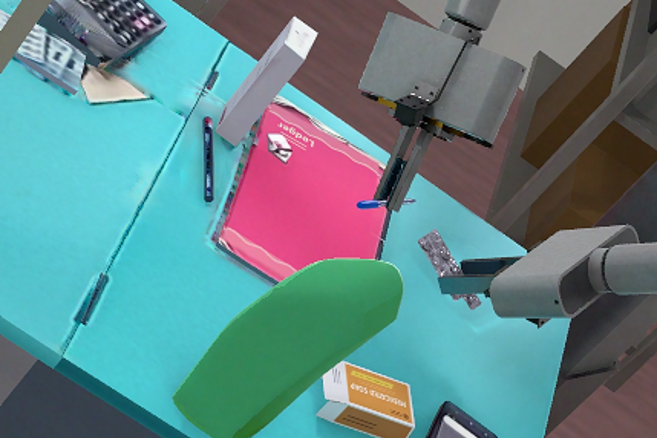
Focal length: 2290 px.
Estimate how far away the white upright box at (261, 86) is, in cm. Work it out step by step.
True size: about 16.1 cm
Opposite edges: (222, 137), (308, 26)
Size in the image = sqrt((308 - 222)^2 + (137 - 26)^2) = 140 px
Distance from the camera = focal length * true size / size in the image = 2290 * 16.1 / 140 = 263.4 cm
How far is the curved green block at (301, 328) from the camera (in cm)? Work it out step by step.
True size: about 25.1 cm
Opposite edges: (189, 420), (383, 262)
Size in the image = sqrt((383 - 189)^2 + (420 - 262)^2) = 250 px
Distance from the camera = focal length * true size / size in the image = 2290 * 25.1 / 250 = 229.9 cm
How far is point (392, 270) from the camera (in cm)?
220.4
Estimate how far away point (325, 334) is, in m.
2.19
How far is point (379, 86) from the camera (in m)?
2.41
